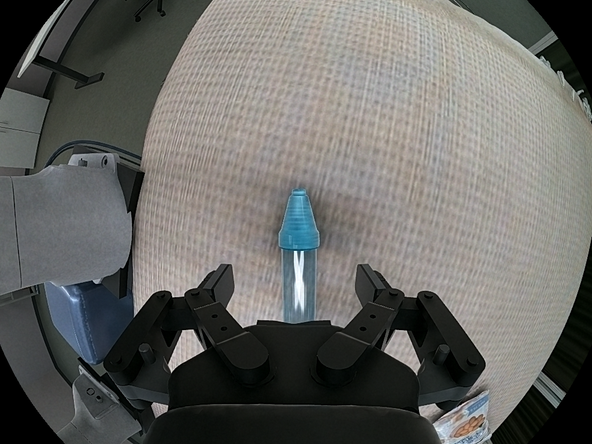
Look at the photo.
- Test item: indicate whether the surface at (424, 7) is located left or right of the gripper.
- Right.
- Distance from the end of the fingers to the surface at (268, 3), please.
- 12.1 in.
- what's the forward distance to the surface at (424, 7) from the fingertips along the tool axis
- 2.7 in.
- Please report the distance between the lens and the surface at (125, 295).
- 8.9 in.
- Which way and how far, horizontally and vertically, to line the fingers up with the surface at (125, 295)?
- Left 9.1 in, down 3.1 in.
